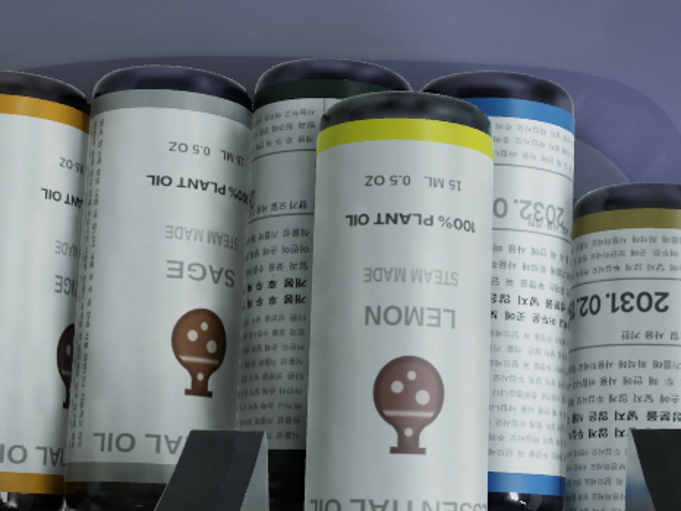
What's the distance to the point at x=63, y=356 from the camera position? Approximately 23.5 cm.
How distant is the point at x=132, y=76 from the white bottle at x=435, y=213? Approximately 5.3 cm.
What's the camera's distance to the white bottle at x=435, y=213? Approximately 20.9 cm.
The point at x=273, y=296 is less than 50 cm from camera, true? Yes.
What's the depth of the point at x=583, y=256 in this frame? Approximately 23.1 cm.
Tell me the distance between the point at x=315, y=461 and the point at x=273, y=296. Approximately 3.0 cm.
What's the depth to the point at x=315, y=461? Approximately 20.9 cm.
The point at x=182, y=112 — depth? Approximately 23.4 cm.
